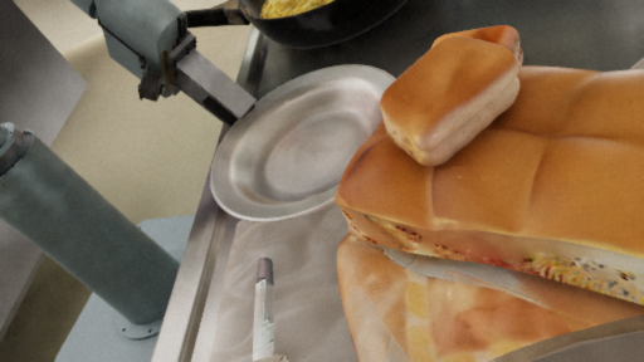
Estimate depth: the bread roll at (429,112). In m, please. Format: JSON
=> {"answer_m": 0.329}
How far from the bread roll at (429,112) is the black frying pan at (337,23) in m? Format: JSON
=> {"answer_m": 0.337}
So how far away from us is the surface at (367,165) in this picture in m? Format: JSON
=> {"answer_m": 0.378}
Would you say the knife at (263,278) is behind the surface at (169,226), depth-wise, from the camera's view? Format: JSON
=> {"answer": false}
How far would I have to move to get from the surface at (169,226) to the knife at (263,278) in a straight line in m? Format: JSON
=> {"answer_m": 1.127}
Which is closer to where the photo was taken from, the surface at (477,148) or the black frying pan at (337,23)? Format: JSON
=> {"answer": "surface at (477,148)"}
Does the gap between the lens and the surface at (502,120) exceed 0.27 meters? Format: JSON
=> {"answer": true}
